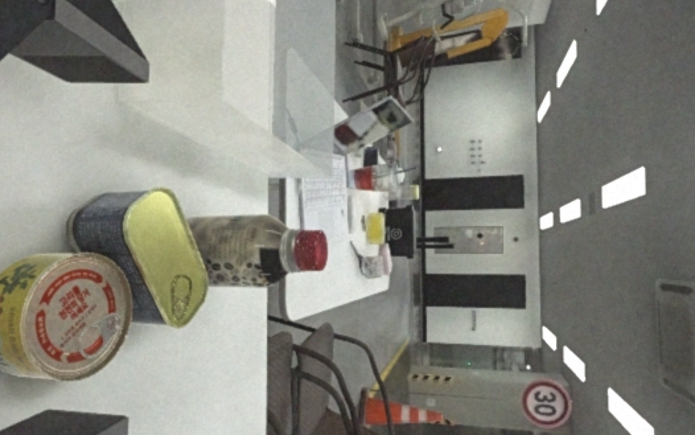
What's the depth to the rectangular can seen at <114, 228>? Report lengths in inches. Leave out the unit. 10.8
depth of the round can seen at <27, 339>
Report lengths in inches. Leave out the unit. 8.9
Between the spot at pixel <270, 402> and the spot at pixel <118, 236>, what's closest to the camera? spot at pixel <118, 236>
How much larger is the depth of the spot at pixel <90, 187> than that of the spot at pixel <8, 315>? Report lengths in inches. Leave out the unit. 3.2
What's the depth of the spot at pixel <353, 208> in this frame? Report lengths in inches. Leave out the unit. 53.3
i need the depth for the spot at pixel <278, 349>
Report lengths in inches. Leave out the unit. 58.2
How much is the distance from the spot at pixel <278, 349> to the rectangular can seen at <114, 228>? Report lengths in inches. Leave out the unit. 50.8
